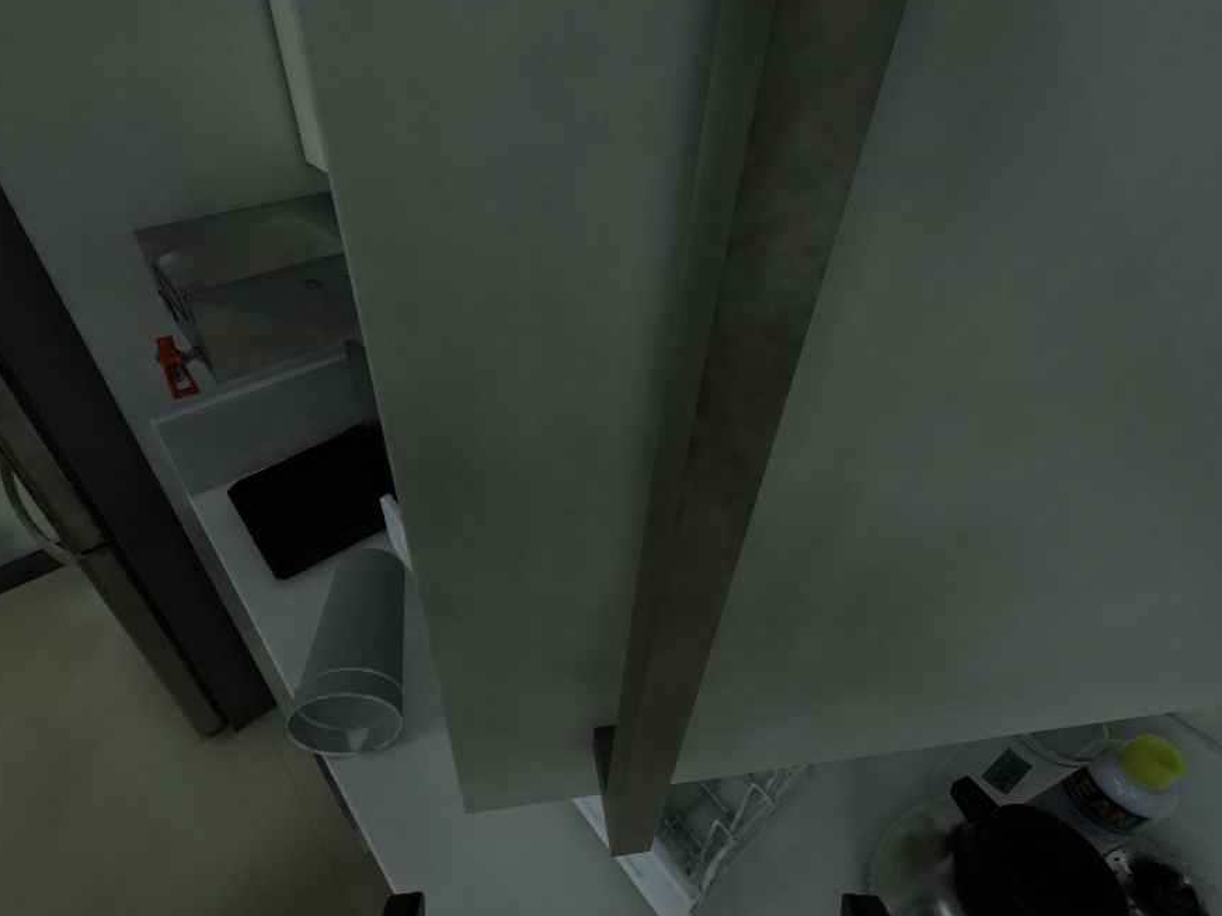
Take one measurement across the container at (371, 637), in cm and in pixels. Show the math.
Physical size ≈ 10.6 cm
Edge pixels: (314, 640), (402, 669)
Size in pixels = √((402 - 314)² + (669 - 640)²) = 93 px
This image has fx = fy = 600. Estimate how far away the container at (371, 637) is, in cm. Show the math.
Distance = focal length × physical size / size in pixels = 600 × 10.6 / 93 = 68.4 cm
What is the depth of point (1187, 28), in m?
0.09
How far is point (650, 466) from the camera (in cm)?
12.3
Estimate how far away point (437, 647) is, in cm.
15.3
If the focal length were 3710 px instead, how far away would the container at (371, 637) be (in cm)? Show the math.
Distance = focal length × physical size / size in pixels = 3710 × 10.6 / 93 = 422.9 cm
